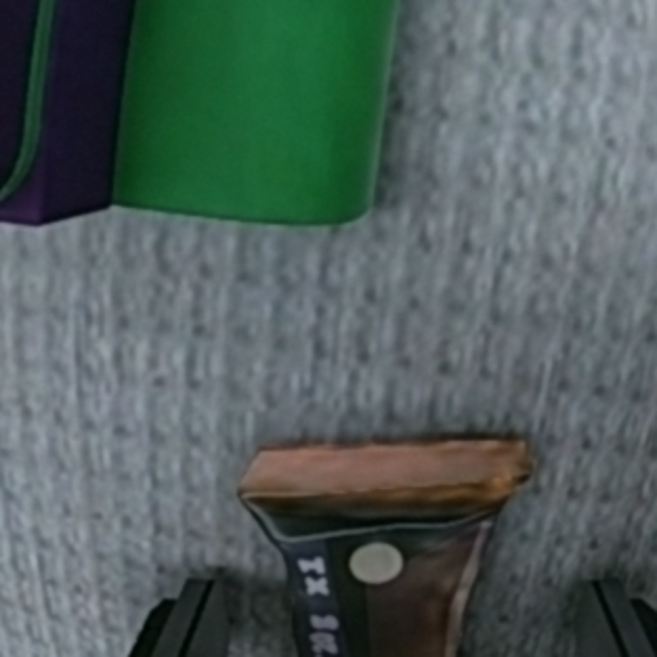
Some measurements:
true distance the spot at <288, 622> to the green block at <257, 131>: 11.3cm
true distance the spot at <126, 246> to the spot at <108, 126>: 4.9cm
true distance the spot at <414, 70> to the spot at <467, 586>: 9.8cm
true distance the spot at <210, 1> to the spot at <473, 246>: 6.4cm
